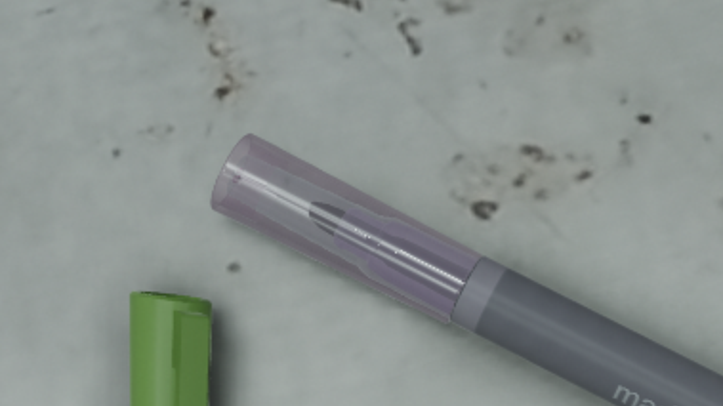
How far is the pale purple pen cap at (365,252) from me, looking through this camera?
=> approximately 27.5 cm
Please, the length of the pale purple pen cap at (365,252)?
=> approximately 4.0 cm
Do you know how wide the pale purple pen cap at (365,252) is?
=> approximately 1.2 cm
